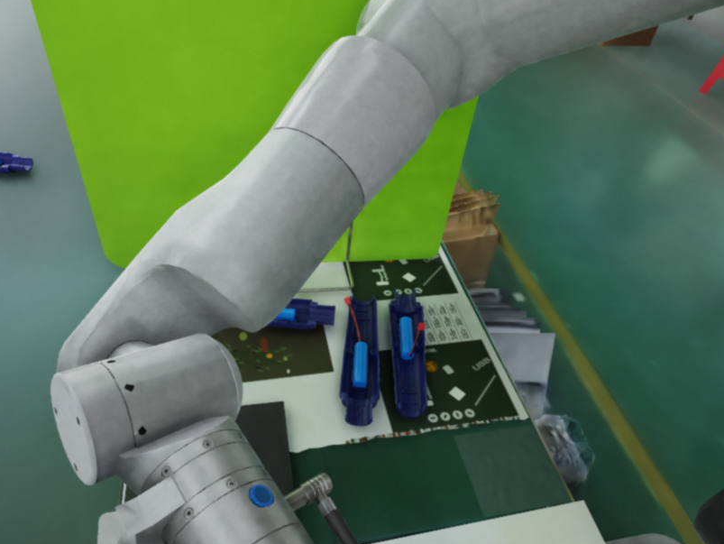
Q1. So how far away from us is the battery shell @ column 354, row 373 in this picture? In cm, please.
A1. 54.1 centimeters.

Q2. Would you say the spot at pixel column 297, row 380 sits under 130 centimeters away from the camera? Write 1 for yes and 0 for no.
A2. 1

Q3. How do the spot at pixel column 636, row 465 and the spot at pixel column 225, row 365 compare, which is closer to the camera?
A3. The spot at pixel column 225, row 365.

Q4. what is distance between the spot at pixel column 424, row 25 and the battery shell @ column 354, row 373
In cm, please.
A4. 31.9 centimeters.

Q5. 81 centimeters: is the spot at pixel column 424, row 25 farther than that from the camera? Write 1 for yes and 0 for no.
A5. 0

